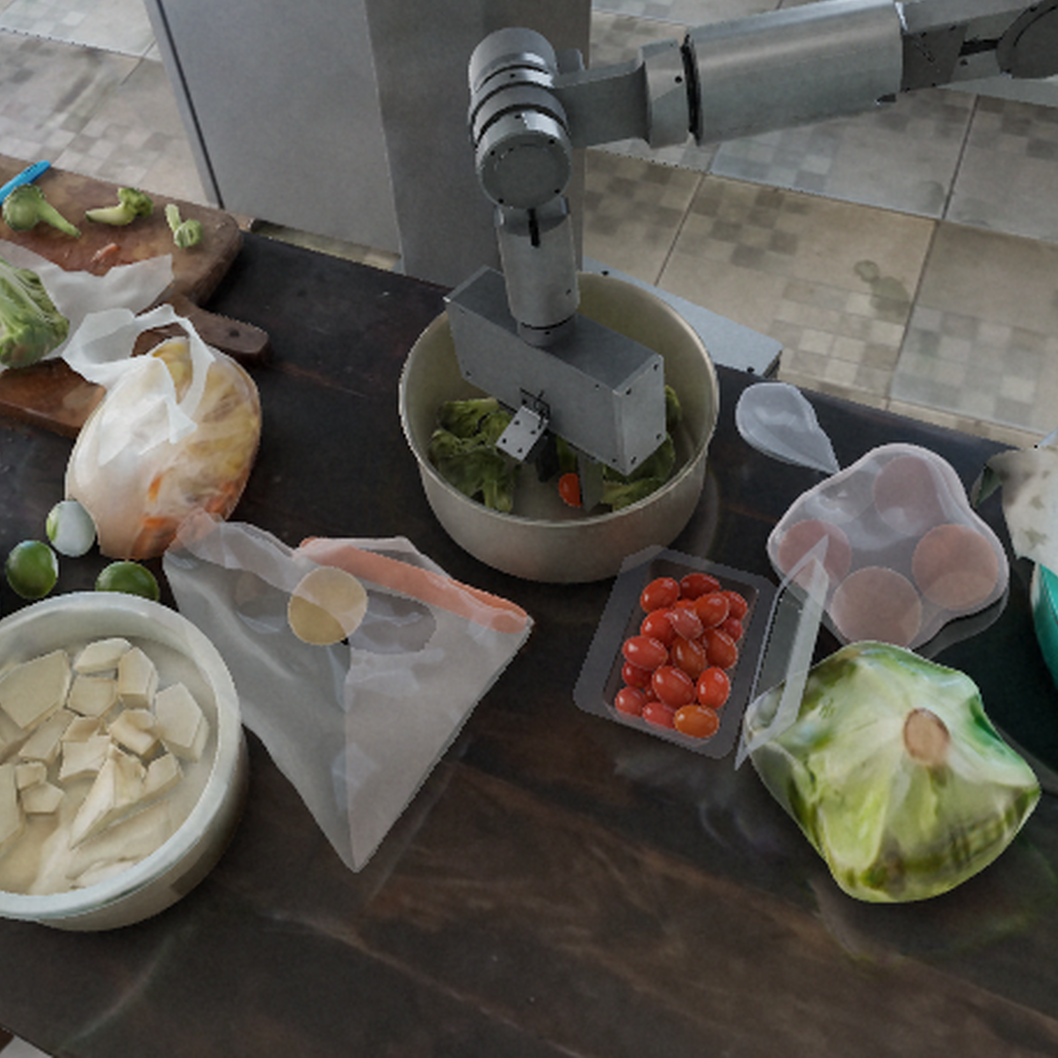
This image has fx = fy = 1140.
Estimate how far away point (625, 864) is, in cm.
77.4
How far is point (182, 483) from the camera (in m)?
0.931
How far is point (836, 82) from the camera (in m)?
0.656
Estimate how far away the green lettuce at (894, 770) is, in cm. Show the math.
Real size ≈ 14.0 cm
Opposite edges: (810, 840), (981, 699)
Apparent size = sqrt((981 - 810)^2 + (840 - 699)^2) = 222 px
Distance from the camera = focal length * real size / apparent size = 1140 * 14.0 / 222 = 71.9 cm
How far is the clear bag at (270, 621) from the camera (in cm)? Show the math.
Real size ≈ 24.2 cm
Opposite edges: (167, 548), (447, 748)
Apparent size = sqrt((447 - 167)^2 + (748 - 548)^2) = 344 px
Distance from the camera = focal length * real size / apparent size = 1140 * 24.2 / 344 = 80.2 cm
